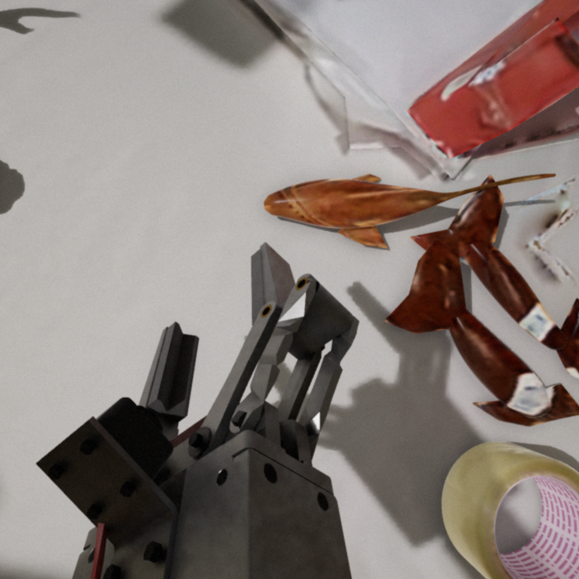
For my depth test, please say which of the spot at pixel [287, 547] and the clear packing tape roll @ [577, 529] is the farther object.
The clear packing tape roll @ [577, 529]
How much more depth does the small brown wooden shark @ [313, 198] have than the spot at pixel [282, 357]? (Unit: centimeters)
17.5 centimeters
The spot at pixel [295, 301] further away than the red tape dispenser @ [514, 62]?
No
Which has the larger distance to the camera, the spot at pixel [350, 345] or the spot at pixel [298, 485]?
The spot at pixel [350, 345]
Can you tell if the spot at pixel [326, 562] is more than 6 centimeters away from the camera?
Yes
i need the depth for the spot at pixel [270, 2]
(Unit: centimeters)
35.6 centimeters
